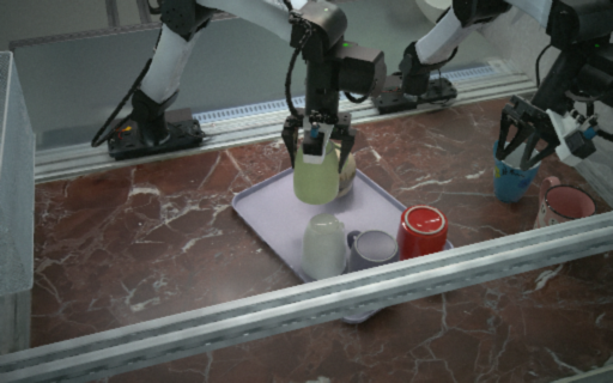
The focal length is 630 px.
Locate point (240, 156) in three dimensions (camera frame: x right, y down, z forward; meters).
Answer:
(-0.144, -0.076, 1.361)

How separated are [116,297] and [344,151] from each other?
1.526 feet

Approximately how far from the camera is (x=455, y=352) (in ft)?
3.312

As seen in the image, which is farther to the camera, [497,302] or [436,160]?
[436,160]

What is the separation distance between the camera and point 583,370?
0.987 m

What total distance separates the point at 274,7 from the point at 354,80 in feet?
0.552

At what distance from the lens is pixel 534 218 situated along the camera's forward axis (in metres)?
1.230

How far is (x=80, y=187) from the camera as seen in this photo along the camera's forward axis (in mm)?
1289

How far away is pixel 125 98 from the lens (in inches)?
48.58

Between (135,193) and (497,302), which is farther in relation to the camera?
(135,193)

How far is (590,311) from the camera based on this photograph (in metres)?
1.069

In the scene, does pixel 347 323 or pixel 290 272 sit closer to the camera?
pixel 347 323

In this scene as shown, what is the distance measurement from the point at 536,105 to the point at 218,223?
2.002ft

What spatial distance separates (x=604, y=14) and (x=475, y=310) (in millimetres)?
506

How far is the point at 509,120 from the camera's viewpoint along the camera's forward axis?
1.010 meters

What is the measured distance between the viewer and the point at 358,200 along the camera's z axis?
1.260 m

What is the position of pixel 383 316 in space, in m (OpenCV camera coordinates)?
(0.130, 0.211, 1.060)
